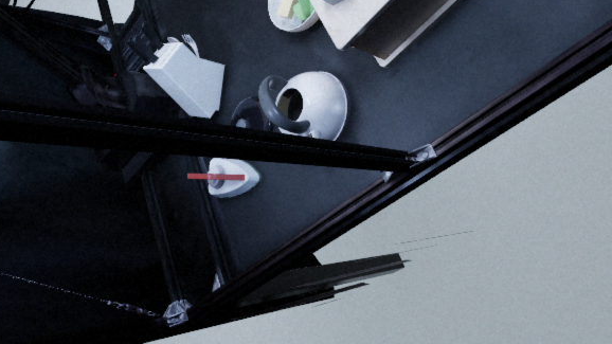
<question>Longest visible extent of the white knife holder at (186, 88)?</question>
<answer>14.5cm</answer>
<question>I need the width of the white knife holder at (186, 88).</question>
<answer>9.9cm</answer>
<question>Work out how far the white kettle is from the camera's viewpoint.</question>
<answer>66.2cm</answer>
